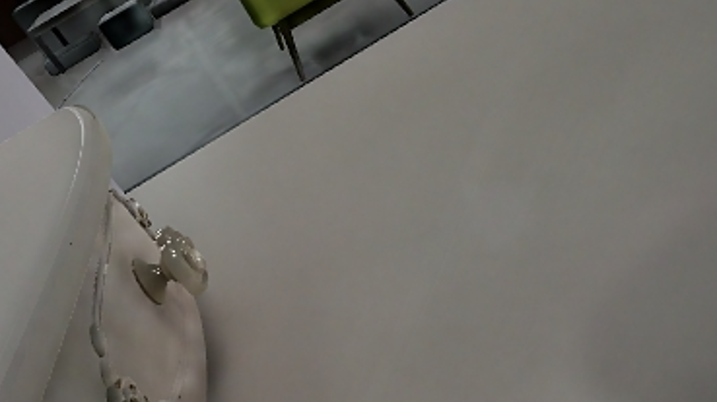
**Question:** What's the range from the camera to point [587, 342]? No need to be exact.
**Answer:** The camera is 7 inches from point [587, 342].

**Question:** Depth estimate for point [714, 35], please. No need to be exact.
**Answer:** That's 11 inches.

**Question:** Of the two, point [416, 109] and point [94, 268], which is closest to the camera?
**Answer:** It's point [94, 268].

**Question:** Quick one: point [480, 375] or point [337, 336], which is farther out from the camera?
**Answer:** Point [337, 336] is farther.

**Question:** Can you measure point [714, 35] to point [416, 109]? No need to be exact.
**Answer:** Looks like 5 inches.

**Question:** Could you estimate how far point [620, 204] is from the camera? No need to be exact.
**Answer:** 9 inches or so.

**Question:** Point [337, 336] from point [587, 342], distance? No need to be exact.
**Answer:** I'd say 3 inches.

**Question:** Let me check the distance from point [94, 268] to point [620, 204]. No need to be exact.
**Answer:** 7 inches or so.

